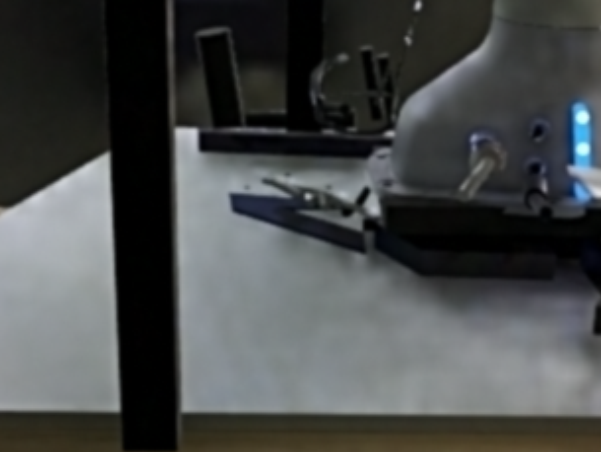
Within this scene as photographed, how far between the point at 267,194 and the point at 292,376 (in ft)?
1.267

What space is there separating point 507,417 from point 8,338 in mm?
349

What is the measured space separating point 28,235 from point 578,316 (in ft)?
1.525

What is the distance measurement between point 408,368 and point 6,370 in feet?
0.876

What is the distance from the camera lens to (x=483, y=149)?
0.944 metres

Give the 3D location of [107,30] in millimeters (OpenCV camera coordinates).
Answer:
(-103, -104, 687)

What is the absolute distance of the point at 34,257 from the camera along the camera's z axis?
1.043m

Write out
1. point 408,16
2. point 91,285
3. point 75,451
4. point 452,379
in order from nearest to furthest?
point 75,451
point 452,379
point 91,285
point 408,16

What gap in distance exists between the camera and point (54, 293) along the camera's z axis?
3.191ft

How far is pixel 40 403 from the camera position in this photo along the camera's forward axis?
2.631 ft

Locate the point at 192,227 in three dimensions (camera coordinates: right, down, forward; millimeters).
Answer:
(-94, 2, 1115)

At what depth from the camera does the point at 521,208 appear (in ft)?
3.295

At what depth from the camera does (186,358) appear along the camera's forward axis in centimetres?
86.7

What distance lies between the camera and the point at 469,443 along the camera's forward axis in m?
0.787

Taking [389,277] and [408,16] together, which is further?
[408,16]

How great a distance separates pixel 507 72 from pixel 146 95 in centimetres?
40.2

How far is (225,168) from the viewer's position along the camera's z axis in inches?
50.51

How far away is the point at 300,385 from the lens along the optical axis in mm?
830

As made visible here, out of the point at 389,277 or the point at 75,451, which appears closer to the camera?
the point at 75,451

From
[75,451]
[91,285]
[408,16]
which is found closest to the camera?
[75,451]

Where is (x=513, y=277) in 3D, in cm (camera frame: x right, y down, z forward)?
(16.8, 4.0, 100.9)

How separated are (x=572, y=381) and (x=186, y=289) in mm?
307
